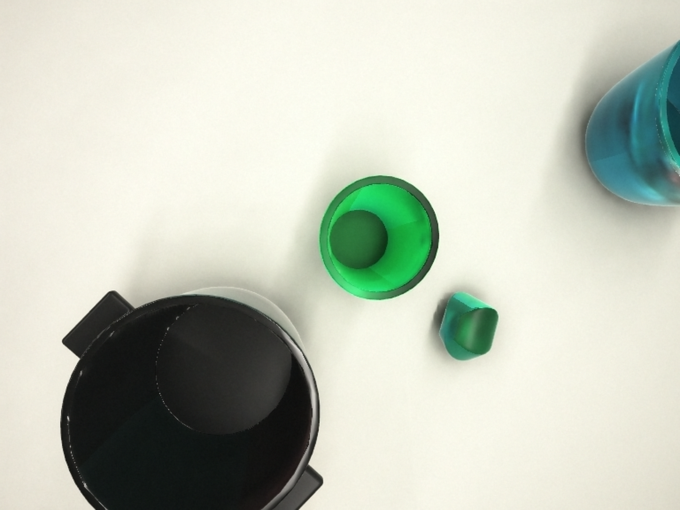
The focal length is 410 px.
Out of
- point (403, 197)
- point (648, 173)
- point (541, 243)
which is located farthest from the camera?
point (541, 243)

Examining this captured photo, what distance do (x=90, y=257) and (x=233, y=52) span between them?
0.161 metres

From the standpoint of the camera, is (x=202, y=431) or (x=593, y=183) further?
(x=593, y=183)

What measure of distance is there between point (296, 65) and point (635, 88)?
20.7cm

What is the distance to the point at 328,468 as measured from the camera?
27.5 cm

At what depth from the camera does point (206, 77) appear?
0.264m

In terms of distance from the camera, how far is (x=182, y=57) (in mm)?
263

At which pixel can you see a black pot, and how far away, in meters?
[215,438], 0.263 meters

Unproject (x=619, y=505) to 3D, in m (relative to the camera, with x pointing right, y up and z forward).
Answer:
(0.204, -0.183, 0.297)

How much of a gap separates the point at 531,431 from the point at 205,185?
283 millimetres

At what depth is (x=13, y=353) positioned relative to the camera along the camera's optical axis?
25.5 centimetres

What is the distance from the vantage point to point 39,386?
256 mm

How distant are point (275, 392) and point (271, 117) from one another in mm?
183

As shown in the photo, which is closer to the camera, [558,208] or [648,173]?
[648,173]

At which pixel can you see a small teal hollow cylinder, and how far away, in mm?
(467, 320), 252 mm

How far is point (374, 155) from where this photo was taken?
27.6 centimetres

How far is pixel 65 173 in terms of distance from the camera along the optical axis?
25.7 cm

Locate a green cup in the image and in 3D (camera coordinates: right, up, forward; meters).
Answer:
(387, 262), at (0.030, -0.005, 0.258)

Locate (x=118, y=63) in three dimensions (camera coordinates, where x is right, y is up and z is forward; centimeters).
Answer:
(-14.2, 12.2, 25.9)

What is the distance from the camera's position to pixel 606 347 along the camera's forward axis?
0.965ft
